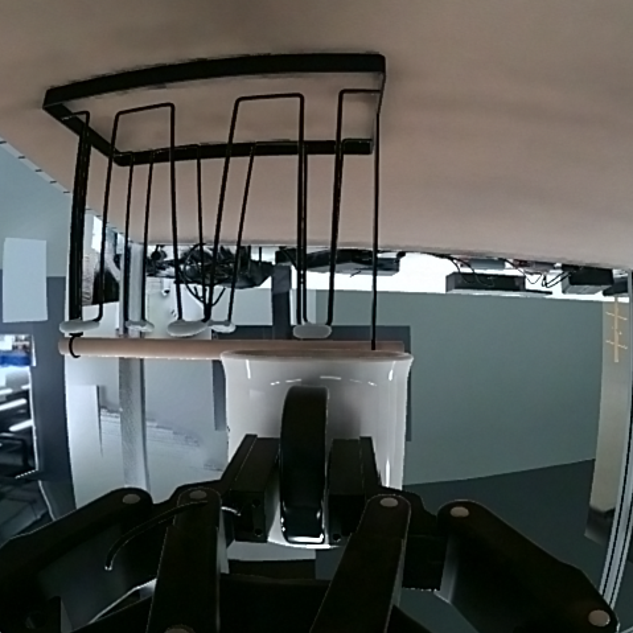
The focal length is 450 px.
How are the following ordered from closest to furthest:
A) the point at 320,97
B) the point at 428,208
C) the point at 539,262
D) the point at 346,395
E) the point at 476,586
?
the point at 476,586
the point at 346,395
the point at 320,97
the point at 428,208
the point at 539,262

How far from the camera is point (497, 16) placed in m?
0.180

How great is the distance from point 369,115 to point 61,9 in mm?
224

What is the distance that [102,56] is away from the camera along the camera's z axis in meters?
0.215

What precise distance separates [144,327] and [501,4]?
329 millimetres

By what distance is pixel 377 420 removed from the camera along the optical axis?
0.185 m

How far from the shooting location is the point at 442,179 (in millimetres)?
442

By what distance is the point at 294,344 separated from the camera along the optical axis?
28.7 centimetres

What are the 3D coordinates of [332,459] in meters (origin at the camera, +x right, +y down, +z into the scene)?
(0.005, 0.049, 0.148)

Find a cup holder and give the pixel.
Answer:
(205, 152)

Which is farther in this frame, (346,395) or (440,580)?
(346,395)

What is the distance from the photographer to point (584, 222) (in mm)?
557

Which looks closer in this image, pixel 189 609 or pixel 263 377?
pixel 189 609

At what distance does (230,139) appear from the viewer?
0.259m

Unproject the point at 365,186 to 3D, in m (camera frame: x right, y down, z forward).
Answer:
(0.054, -0.145, 0.482)

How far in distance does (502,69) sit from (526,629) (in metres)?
0.279

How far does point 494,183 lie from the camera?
439mm

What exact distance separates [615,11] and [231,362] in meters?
0.258
